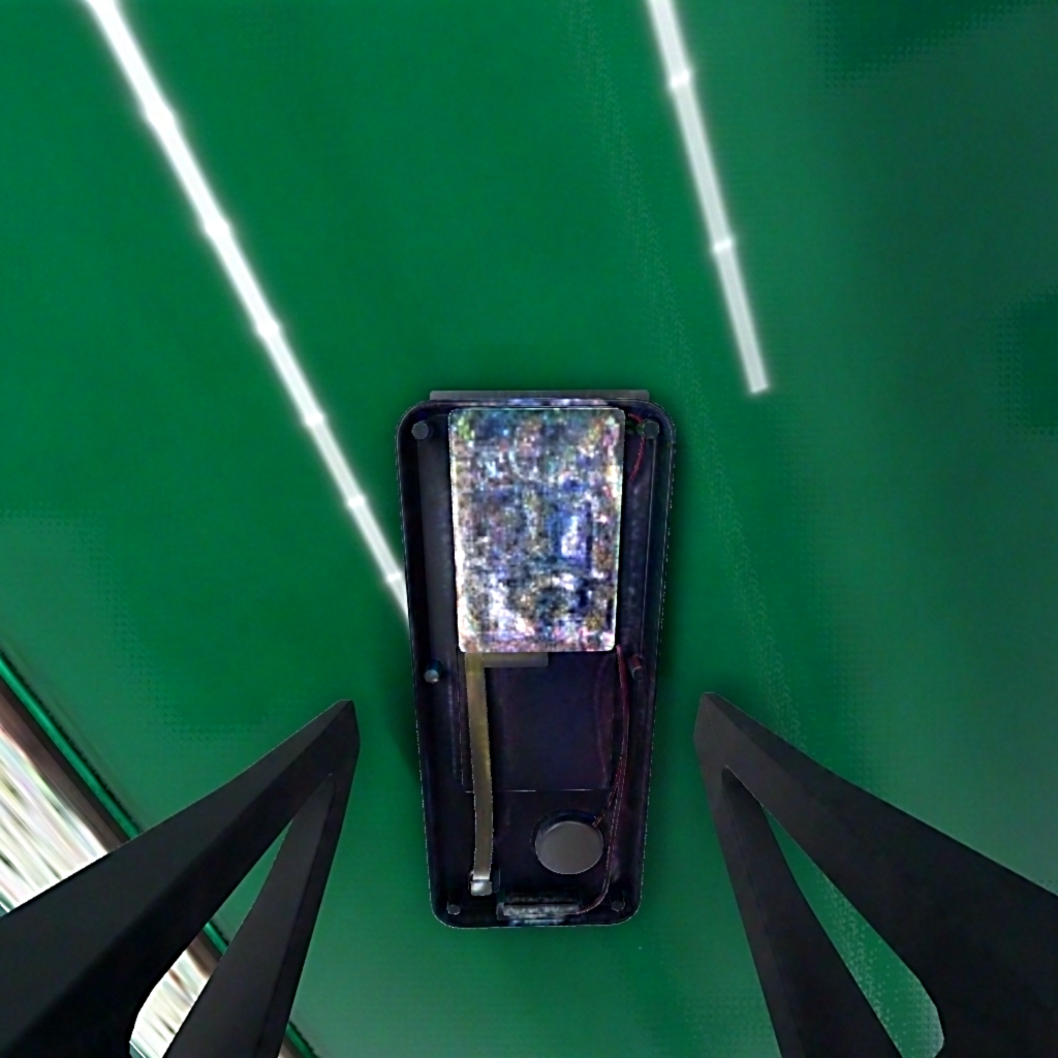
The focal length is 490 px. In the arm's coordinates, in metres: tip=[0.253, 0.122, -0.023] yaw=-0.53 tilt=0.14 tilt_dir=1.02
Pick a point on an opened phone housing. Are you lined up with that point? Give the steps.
Opened phone housing: at (501, 708)
Spot straight below the gripper: (526, 703)
Error right in the picture ≈ -0.006 m
Error up in the picture ≈ -0.001 m
Picture right, in the arm's axes = (cos(yaw), sin(yaw)) = (cos(-0.53), sin(-0.53)) = (0.863, -0.506)
Picture up, in the arm's axes = (-sin(yaw), cos(yaw)) = (0.506, 0.863)
Move = error right × picture right + error up × picture up = -0.006 × (0.863, -0.506) + (-0.001) × (0.506, 0.863) = (-0.006, 0.002) m
New position = tip + move = (0.253, 0.122) + (-0.006, 0.002) = (0.247, 0.124) m
Length of the move = √((-0.006)² + 0.002²) = 0.006 m
Lined up (within 0.02 m)? 0.006 < 0.02, so yes
